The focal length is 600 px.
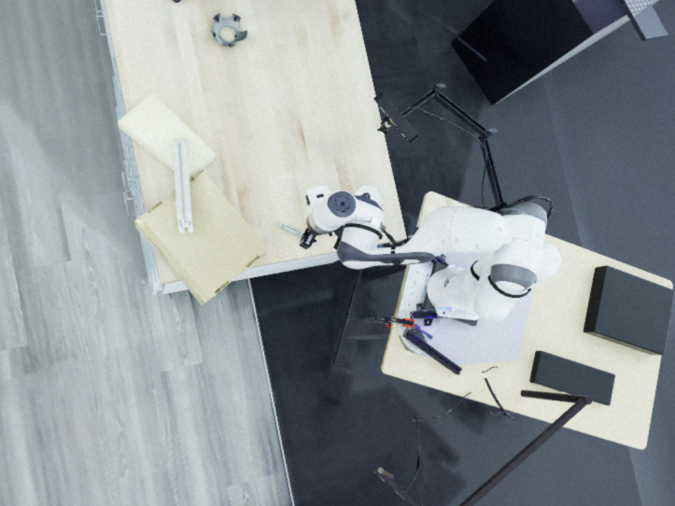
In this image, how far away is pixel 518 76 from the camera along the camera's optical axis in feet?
9.739

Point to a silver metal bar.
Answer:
[182, 178]

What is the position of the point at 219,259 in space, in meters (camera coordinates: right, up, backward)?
(-0.343, -0.018, -1.741)

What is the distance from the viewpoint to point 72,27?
2656 mm

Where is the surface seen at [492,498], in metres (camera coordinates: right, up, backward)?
(0.757, -1.199, -2.926)

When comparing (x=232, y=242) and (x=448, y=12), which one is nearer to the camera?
(x=232, y=242)

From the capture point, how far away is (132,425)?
2.482m

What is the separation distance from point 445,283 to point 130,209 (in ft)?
4.721

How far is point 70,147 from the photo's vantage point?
257.7cm

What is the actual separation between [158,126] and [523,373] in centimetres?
150.6

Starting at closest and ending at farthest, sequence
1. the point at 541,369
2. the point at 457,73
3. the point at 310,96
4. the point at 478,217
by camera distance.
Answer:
the point at 478,217
the point at 310,96
the point at 541,369
the point at 457,73

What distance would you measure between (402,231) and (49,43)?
5.888 ft

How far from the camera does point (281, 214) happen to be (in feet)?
6.259

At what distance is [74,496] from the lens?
7.791ft

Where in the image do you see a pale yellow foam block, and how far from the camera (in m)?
[147, 133], 1.769 m

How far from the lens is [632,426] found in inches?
90.18

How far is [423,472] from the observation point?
2.839 meters

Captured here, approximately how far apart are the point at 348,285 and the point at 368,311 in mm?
157
